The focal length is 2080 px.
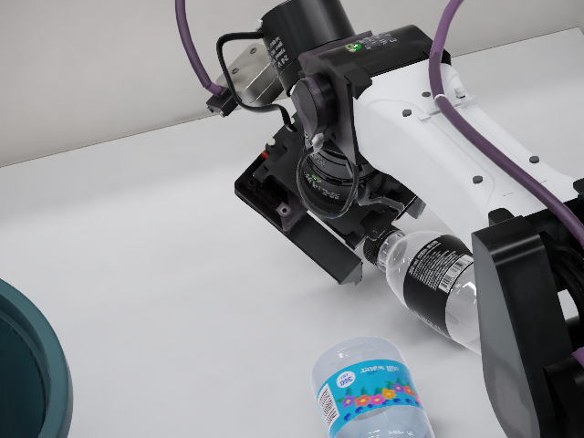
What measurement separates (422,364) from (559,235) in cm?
37.7

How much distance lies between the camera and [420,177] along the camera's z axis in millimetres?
1178

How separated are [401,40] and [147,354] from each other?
34.5cm

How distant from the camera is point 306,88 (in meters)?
1.246

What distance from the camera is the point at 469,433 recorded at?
4.606 feet

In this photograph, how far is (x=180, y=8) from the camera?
1.423m

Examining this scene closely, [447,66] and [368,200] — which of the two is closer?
[447,66]

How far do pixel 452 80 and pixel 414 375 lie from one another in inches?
11.92

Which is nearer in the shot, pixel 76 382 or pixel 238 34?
pixel 238 34

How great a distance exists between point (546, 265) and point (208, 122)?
2.077 feet

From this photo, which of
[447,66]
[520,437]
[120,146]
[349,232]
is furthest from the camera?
[120,146]

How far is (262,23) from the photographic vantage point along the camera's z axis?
1341mm

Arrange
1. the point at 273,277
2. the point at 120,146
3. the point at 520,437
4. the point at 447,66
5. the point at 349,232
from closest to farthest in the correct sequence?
the point at 520,437 → the point at 447,66 → the point at 349,232 → the point at 273,277 → the point at 120,146

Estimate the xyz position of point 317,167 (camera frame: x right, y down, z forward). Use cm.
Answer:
(1.6, -3.3, 134.9)

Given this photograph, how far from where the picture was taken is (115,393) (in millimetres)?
1448

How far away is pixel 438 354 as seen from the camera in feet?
4.786

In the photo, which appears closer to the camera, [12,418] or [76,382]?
[12,418]

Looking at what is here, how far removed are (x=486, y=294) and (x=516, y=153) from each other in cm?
9.6

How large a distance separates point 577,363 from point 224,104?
0.425 meters

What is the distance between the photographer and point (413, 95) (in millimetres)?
1196

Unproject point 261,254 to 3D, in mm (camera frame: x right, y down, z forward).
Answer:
(-23, 26, 1542)

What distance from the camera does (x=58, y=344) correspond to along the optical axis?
3.737 ft

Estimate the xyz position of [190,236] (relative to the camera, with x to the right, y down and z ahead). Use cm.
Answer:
(-7.6, 1.3, 156.0)
